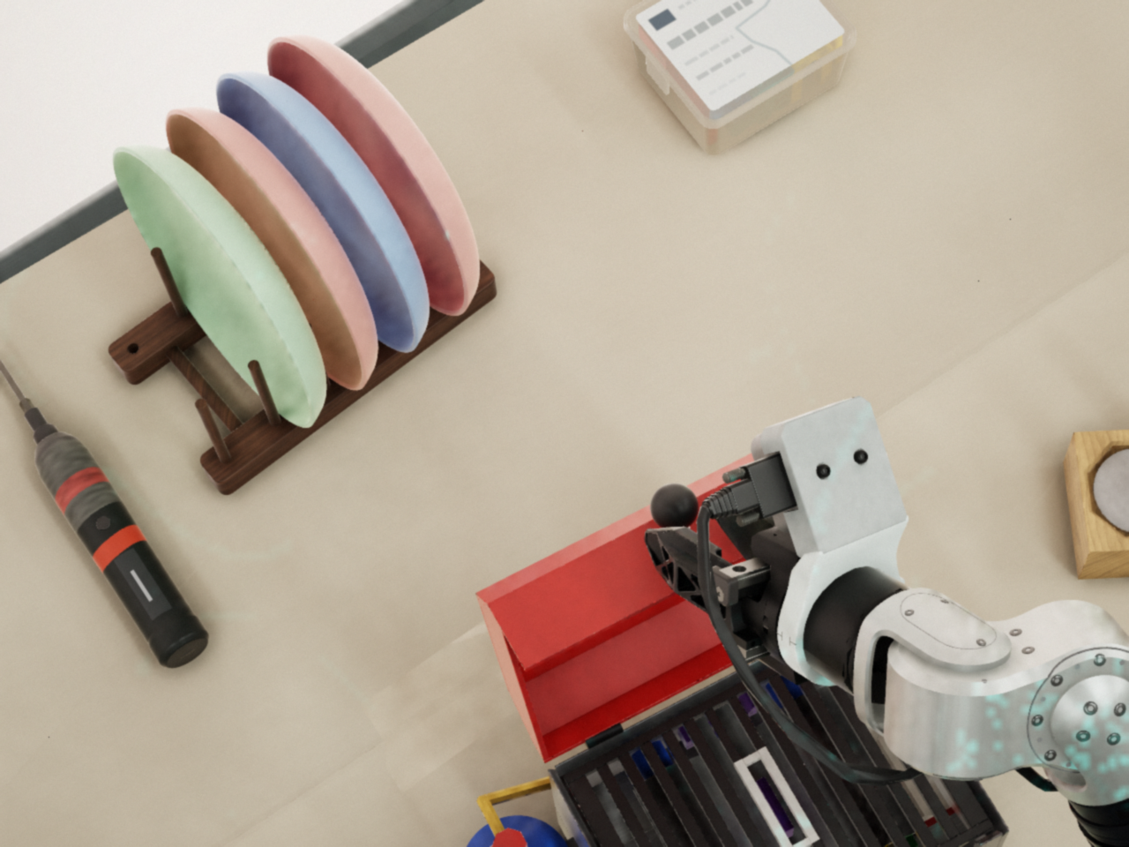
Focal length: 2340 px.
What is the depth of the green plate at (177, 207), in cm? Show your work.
Actual span ≈ 17.4 cm
Edge pixels: (137, 143), (318, 415)
Span in pixels = sqrt((318 - 137)^2 + (415 - 143)^2) = 327 px
Depth = focal length * actual span / span in pixels = 2340 * 17.4 / 327 = 124.5 cm
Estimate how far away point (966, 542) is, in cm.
132.7
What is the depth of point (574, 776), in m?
1.18
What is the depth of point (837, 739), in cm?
117.9
